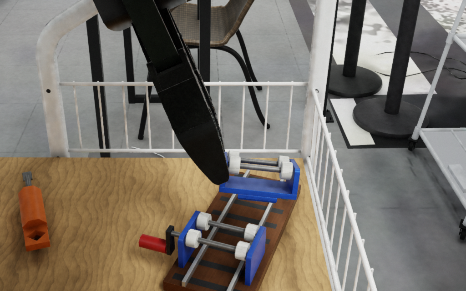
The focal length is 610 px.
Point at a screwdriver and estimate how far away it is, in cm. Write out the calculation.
Pixel: (37, 223)
Opposite edges: (20, 212), (44, 208)
Span in pixels = sqrt((44 - 20)^2 + (212 - 208)^2) = 24 px
Real span: about 1.9 cm
Distance = focal length * real span / span in pixels = 610 * 1.9 / 24 = 48.3 cm
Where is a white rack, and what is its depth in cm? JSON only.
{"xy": [446, 149], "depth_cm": 220.5}
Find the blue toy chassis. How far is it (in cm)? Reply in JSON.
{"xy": [287, 168], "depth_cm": 43.3}
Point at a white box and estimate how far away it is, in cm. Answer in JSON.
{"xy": [453, 169], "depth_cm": 206.9}
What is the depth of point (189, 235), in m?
0.44
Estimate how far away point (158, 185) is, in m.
0.56
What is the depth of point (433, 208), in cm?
205.3
